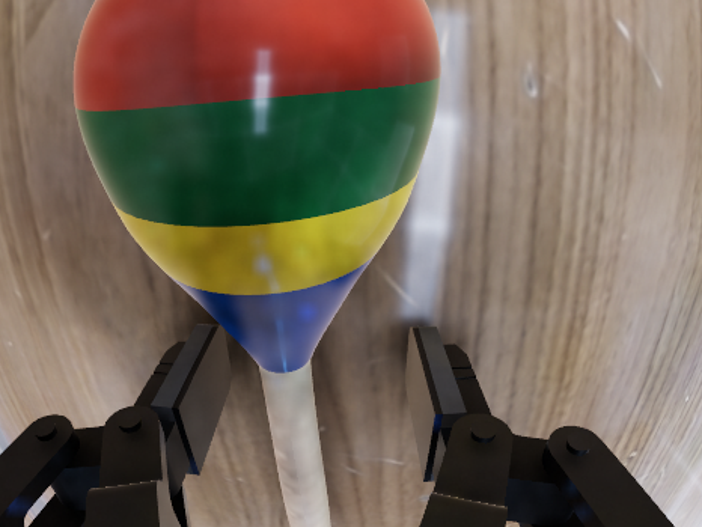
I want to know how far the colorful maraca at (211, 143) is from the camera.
4.5 cm.
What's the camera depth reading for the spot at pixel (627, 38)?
9.2 cm.
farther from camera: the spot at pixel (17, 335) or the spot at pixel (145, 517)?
The spot at pixel (17, 335).
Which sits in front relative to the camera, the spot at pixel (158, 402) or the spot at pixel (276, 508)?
The spot at pixel (158, 402).
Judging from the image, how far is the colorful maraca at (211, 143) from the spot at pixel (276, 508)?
15.7 cm.
